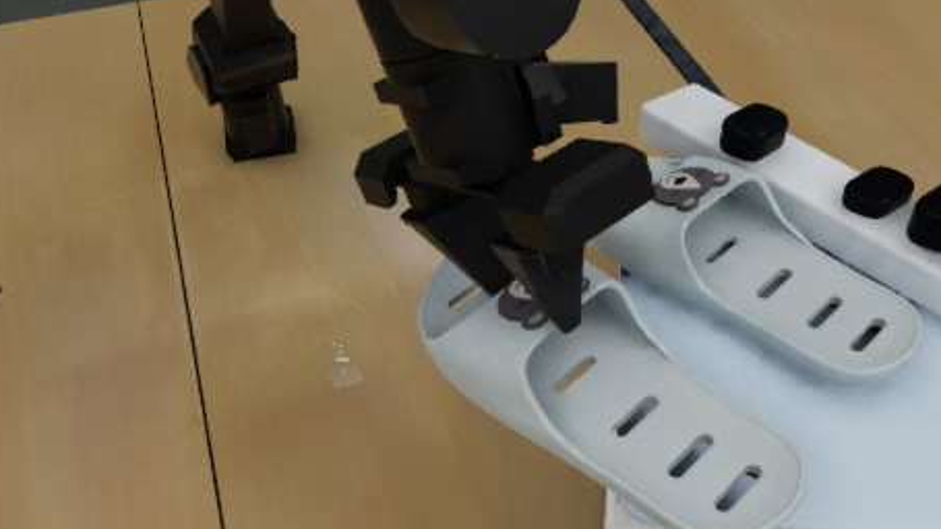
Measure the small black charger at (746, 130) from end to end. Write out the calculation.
True size ≈ 4.6 cm
Edges: (722, 126), (785, 138)
Apparent size = √((785 − 722)² + (138 − 126)²) = 64 px
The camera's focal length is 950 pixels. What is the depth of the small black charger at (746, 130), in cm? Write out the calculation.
Distance = focal length × true size / apparent size = 950 × 4.6 / 64 = 68.3 cm
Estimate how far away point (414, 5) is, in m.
0.365
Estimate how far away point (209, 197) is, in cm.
87.5
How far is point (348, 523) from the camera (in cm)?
65.6
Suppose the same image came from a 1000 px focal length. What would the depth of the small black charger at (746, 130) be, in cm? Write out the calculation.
Distance = focal length × true size / apparent size = 1000 × 4.6 / 64 = 71.9 cm
